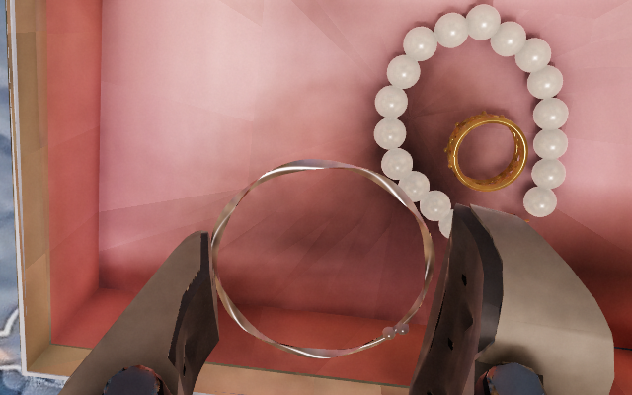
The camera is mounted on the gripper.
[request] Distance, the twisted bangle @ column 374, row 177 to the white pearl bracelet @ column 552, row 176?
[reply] Close to 76 millimeters.
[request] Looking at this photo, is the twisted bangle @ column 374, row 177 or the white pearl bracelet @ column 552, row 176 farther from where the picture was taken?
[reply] The white pearl bracelet is more distant.
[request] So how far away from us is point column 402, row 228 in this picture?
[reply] The depth is 188 millimeters.
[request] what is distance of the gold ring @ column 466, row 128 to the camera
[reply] Around 165 millimeters.
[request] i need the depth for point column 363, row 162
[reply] Depth: 181 millimeters.
